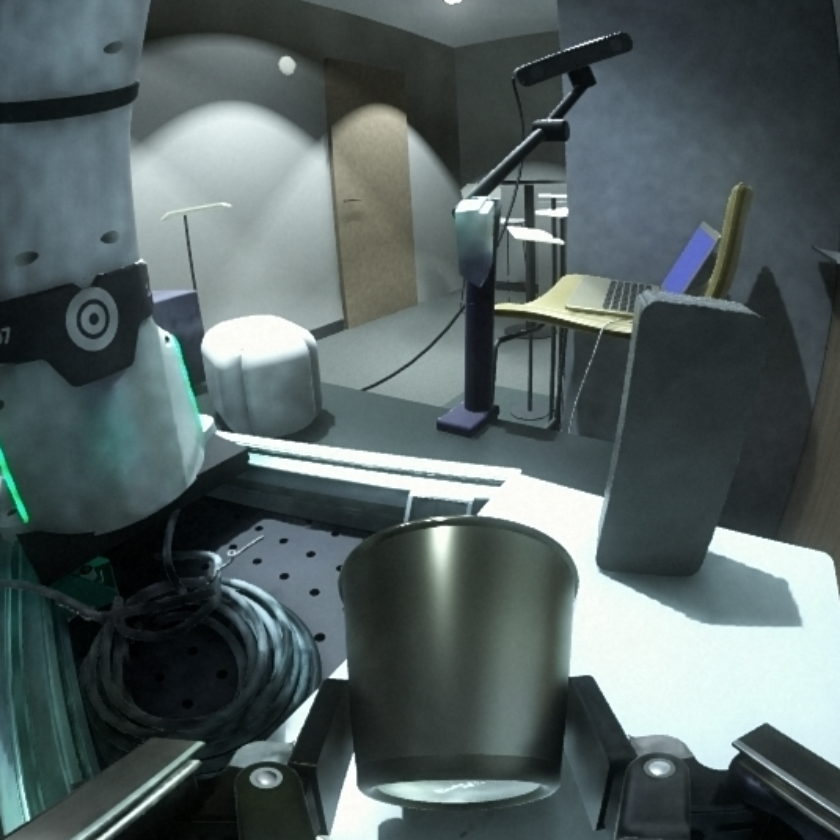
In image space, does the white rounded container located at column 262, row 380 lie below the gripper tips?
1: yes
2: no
2

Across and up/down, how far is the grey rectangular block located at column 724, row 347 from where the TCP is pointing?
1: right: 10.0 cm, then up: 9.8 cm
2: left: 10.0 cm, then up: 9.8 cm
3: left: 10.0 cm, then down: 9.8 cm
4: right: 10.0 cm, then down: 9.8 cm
1

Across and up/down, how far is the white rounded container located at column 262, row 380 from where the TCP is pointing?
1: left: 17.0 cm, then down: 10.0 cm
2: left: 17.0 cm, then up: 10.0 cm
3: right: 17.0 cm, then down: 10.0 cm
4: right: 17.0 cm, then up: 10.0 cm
2

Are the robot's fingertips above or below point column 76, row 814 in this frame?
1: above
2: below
1

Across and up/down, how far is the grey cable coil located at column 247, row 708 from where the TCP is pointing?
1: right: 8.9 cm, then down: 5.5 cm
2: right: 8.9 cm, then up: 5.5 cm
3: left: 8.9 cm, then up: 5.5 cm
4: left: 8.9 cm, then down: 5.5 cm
4

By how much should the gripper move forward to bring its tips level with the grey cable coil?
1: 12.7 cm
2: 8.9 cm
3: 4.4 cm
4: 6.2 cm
4

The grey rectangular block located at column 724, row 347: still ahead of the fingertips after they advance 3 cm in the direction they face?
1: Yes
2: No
1

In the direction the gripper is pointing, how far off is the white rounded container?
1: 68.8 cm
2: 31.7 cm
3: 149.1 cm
2

